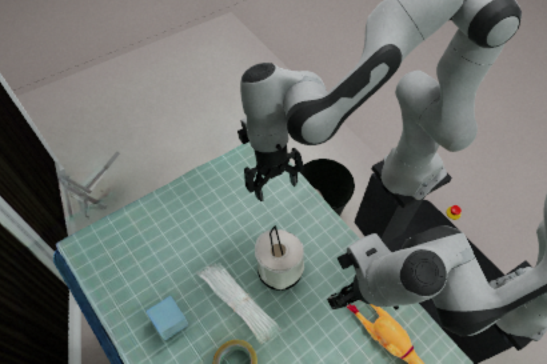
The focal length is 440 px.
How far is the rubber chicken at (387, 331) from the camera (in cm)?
110.0
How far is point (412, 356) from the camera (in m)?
1.112
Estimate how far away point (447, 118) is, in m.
1.082
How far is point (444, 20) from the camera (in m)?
0.838
